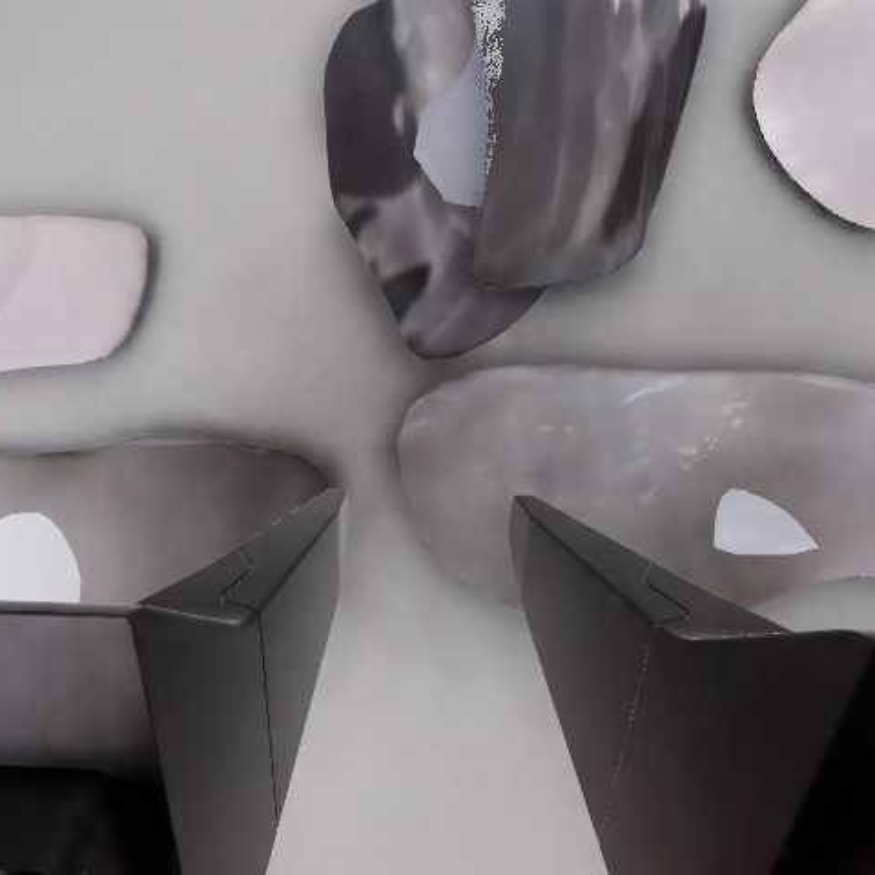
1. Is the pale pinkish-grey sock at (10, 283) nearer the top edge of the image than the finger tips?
yes
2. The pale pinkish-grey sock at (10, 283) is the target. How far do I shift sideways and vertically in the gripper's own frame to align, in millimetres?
left by 97 millimetres / up by 46 millimetres
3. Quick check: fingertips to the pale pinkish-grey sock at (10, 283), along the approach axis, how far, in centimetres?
2.4 centimetres
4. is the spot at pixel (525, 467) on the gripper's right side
yes
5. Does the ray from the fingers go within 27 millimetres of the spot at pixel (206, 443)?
no
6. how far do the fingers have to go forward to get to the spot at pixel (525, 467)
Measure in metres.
0.015 metres
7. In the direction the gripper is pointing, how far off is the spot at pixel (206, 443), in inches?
0.5 inches
